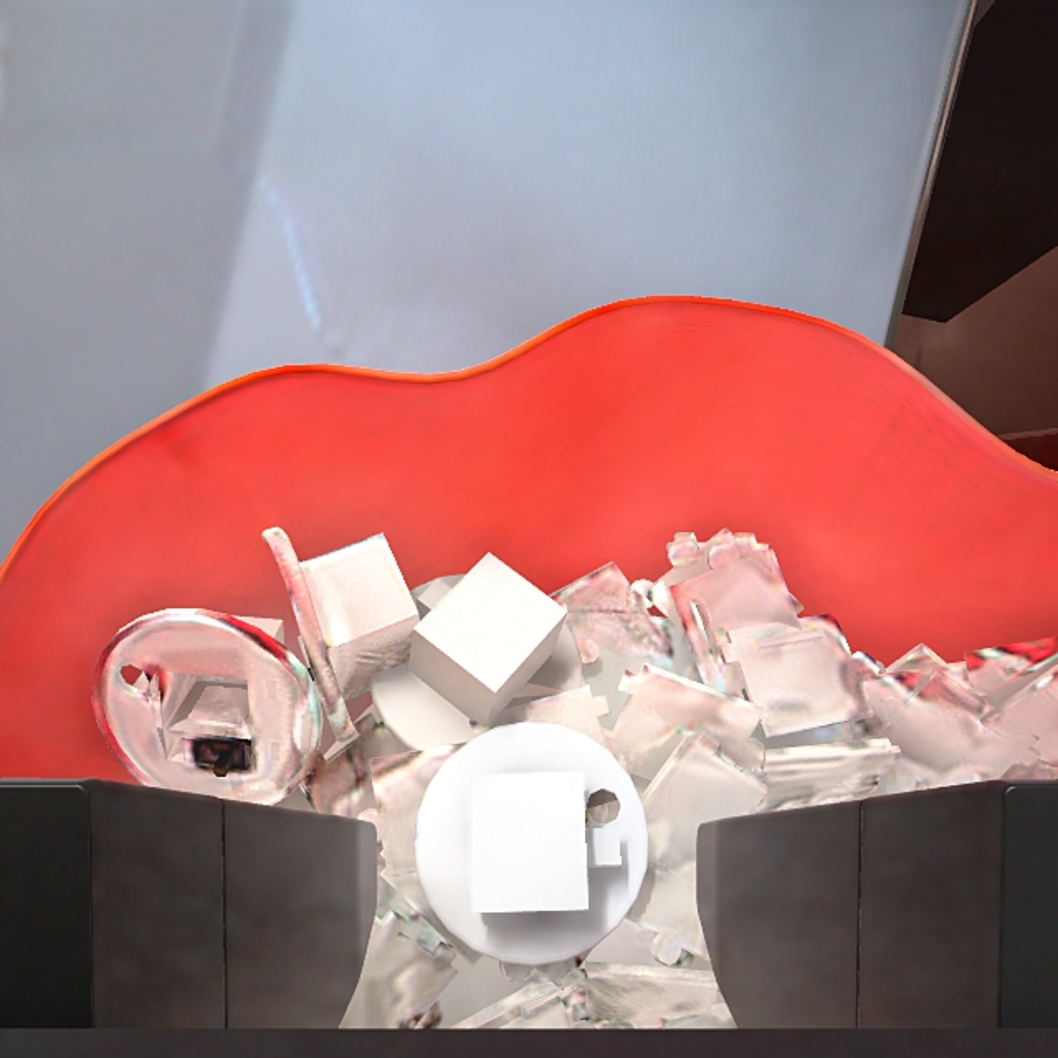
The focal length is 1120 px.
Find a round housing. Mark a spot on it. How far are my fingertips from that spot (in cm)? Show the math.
Where the fingertips would meet: at (536, 856), depth ~ 13.6 cm
Round housing: at (524, 835), depth ~ 14.3 cm
Ahead = object depth - fingertip depth = 14.3 - 13.6 = 0.7 cm
Right of the fingertips ~ -0.1 cm
Down from the fingertips ~ -0.1 cm
Total distance = sqrt(ahead**2 + right**2 + down**2) = sqrt(0.7**2 + (-0.1)**2 + (-0.1)**2) = 0.7 cm
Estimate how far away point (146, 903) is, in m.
0.073
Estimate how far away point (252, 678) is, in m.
0.153
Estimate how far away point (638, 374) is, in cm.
15.8
